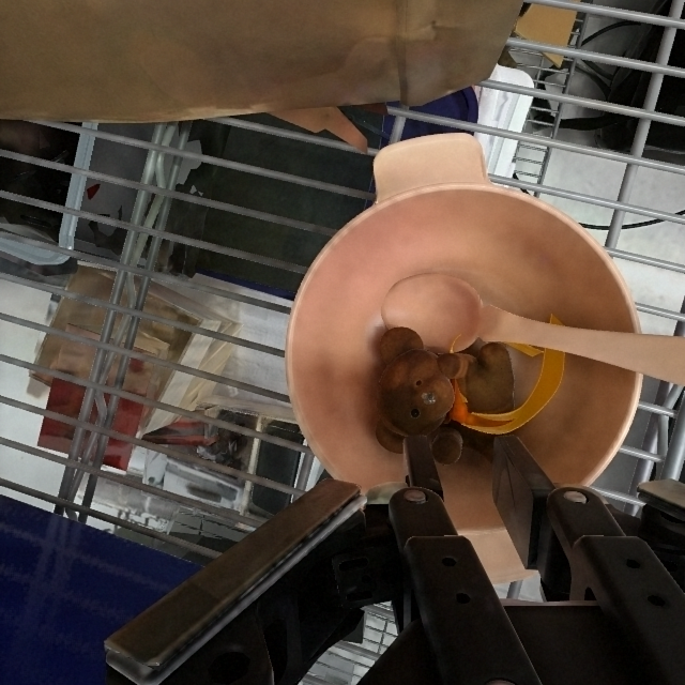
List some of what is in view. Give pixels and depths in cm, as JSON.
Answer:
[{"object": "small teddy bear", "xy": [416, 391], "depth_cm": 19.9}, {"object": "spoon", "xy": [448, 299], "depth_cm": 22.2}]

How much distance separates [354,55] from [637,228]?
0.88 m

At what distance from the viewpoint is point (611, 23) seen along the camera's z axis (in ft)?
3.03

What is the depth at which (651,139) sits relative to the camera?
805 millimetres

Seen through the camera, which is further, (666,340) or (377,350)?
(377,350)

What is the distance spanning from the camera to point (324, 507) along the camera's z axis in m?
0.11

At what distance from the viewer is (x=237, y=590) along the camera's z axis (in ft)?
0.27

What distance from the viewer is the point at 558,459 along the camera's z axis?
19.5 centimetres

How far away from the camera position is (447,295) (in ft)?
0.73

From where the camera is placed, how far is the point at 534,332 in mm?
186

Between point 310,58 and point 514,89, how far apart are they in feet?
0.30

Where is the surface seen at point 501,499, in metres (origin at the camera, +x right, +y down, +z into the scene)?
(0.047, 0.046, 0.154)

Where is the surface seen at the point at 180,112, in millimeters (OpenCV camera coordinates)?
(-75, -107, 244)

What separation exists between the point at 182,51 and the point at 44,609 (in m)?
0.21

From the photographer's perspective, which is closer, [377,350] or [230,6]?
[230,6]

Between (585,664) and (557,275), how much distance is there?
6.11 inches

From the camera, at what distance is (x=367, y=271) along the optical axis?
21.9 centimetres
